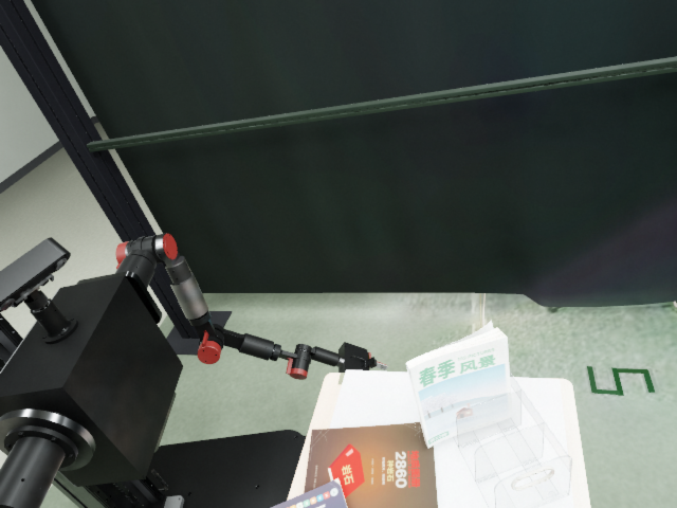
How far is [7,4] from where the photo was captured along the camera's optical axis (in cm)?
163.7

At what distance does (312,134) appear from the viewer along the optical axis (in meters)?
1.84

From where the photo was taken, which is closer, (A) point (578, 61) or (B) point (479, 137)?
(A) point (578, 61)

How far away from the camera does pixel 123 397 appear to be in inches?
39.03

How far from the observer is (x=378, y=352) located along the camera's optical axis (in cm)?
219.2

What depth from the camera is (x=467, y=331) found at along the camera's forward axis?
85.21 inches

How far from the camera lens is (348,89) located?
66.76 inches

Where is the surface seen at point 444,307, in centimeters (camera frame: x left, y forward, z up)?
(-48.8, 230.9, -24.5)

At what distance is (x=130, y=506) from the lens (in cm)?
138.4

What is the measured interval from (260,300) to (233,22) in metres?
1.45

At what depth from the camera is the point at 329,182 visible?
6.452 ft

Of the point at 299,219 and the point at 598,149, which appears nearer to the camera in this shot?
the point at 598,149

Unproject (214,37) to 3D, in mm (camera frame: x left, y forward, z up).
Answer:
(415, 1679, 722)

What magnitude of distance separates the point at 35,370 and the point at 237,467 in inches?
33.06

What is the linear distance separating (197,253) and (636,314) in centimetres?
193.3

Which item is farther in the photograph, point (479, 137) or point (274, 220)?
point (274, 220)

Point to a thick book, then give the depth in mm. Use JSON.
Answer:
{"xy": [450, 375], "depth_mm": 936}

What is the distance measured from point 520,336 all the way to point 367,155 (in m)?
0.98
